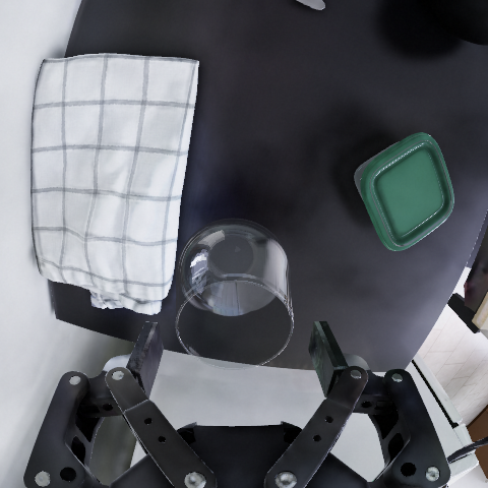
Q: Fingertips to the green square container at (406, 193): how far?
A: Around 173 millimetres.
Q: Fingertips to the white checked towel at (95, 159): how far?
A: Around 175 millimetres.
Q: Fingertips to the surface at (57, 317): how far?
A: Around 261 millimetres.
Q: Fingertips to the surface at (429, 311): how far?
A: Around 291 millimetres.
Q: Fingertips to the surface at (349, 2): how far?
A: Around 287 millimetres.
